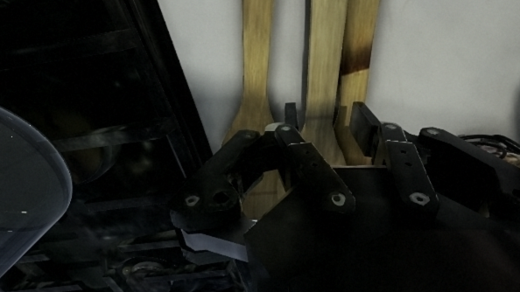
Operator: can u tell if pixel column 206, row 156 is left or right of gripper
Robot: My answer: left.
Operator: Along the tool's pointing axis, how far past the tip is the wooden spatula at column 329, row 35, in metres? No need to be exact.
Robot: 0.01 metres from the fingertips.
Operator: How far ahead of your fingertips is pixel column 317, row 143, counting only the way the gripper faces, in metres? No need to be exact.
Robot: 0.01 metres or so.
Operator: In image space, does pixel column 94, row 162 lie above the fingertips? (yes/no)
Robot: No.
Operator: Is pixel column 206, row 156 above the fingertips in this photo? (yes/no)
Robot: No.
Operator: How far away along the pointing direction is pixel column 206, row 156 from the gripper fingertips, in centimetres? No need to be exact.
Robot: 2 centimetres ahead.
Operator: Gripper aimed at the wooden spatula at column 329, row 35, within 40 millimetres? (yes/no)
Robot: No
